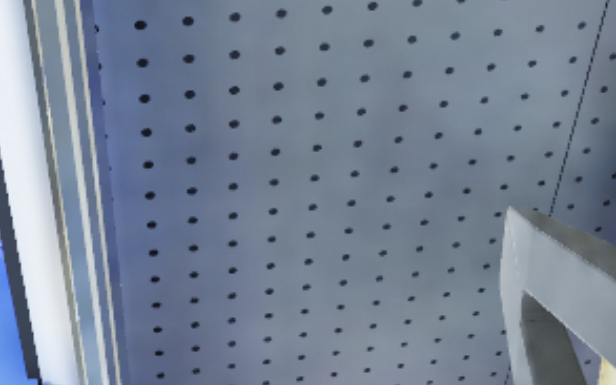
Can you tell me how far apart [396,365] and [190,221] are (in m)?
0.227

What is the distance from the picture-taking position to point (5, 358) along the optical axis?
0.336 m

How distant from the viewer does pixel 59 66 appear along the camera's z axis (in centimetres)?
35.2

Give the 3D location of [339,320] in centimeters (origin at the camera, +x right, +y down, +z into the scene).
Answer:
(2.2, 8.9, 81.5)

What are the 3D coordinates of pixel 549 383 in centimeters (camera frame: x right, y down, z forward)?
(3.2, 2.6, 15.9)

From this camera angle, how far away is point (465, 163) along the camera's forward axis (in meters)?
0.731

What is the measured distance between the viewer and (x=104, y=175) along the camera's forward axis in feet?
2.190

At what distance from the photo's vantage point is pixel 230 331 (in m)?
0.800

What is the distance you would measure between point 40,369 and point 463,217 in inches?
18.55

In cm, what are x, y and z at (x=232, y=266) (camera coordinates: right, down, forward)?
(-4.9, 4.7, 75.5)

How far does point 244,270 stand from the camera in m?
0.760

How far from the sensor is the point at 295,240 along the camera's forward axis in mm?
750

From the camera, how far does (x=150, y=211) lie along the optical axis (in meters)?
0.707

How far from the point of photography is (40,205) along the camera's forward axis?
28.1 cm
